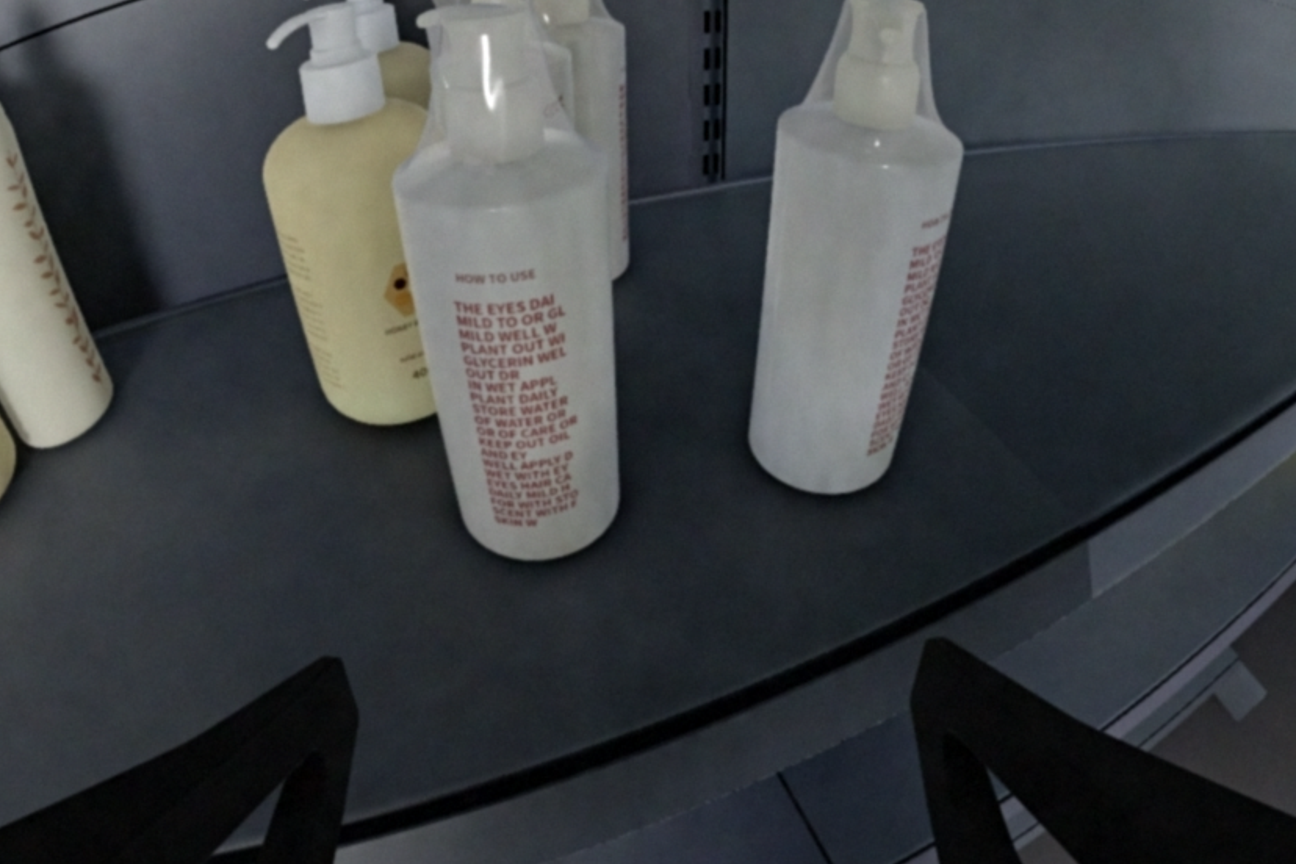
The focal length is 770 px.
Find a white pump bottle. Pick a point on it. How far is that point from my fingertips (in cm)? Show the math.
Where the fingertips would meet: at (630, 688), depth: about 11.1 cm
White pump bottle: at (492, 105), depth: about 17.3 cm
Forward = object depth - fingertip depth = 17.3 - 11.1 = 6.2 cm
Right of the fingertips: about -3.4 cm
Down from the fingertips: about -11.5 cm
Total distance = sqrt(forward^2 + right^2 + down^2) = sqrt(6.2^2 + (-3.4)^2 + (-11.5)^2) = 13.5 cm
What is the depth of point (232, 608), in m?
0.242
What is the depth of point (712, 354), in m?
0.353
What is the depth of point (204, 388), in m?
0.339
